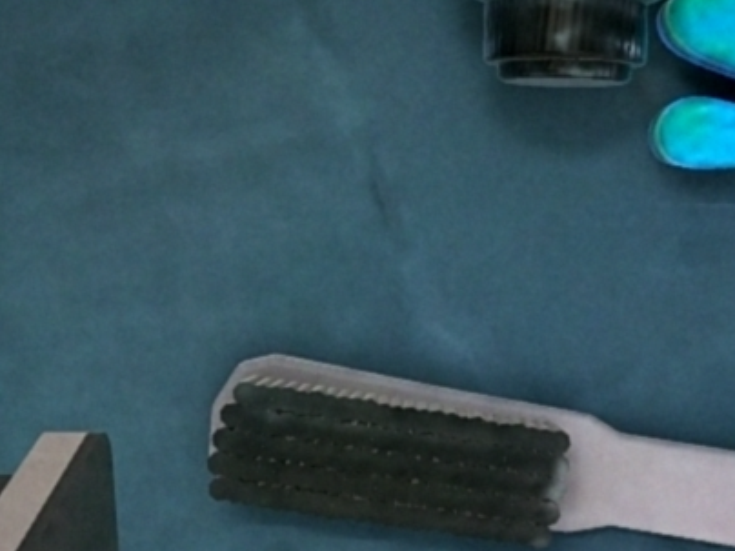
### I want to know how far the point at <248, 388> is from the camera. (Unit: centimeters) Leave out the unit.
35.5

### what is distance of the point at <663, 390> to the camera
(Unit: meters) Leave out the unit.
0.381

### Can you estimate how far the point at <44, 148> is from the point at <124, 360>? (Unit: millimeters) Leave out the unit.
63

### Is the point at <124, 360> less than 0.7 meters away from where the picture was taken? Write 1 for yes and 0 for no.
1

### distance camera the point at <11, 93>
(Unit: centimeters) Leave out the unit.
37.8

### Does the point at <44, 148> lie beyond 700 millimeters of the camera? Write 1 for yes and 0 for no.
0

